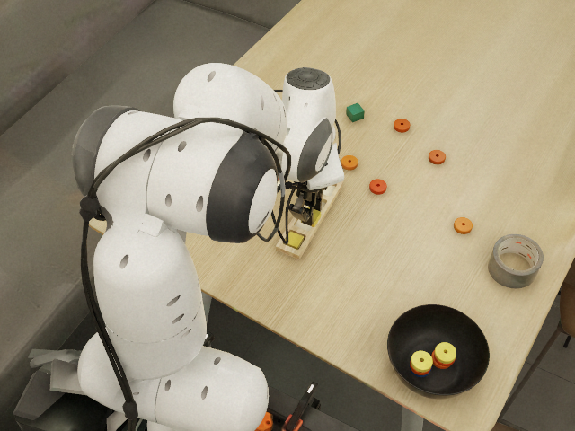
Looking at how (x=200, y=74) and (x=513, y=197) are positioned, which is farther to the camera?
(x=513, y=197)

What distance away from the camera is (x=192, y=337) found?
2.516ft

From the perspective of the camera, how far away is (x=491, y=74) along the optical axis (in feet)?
5.585

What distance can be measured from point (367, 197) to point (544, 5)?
2.777 ft

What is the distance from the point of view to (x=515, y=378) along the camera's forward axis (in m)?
1.207

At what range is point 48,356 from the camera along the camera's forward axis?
4.324ft

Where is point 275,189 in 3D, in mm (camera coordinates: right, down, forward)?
(-12, -26, 697)

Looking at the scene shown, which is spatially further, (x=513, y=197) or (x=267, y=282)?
(x=513, y=197)

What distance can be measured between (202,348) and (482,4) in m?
1.384

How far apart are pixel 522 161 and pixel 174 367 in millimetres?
1022

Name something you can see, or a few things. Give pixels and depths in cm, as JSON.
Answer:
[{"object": "grey tape roll", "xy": [517, 241], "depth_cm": 133.9}, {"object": "black bowl", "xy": [424, 332], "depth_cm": 125.4}, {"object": "yellow disc", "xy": [448, 360], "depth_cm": 119.2}]

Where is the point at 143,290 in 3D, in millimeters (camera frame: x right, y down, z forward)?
(-140, 73, 675)

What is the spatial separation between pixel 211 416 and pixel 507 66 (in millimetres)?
1239

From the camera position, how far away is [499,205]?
144.7cm

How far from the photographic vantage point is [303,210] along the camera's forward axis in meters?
1.251

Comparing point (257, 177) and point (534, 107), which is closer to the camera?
point (257, 177)

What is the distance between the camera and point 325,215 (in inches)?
56.62

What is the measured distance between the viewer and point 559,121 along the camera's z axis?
1.595 meters
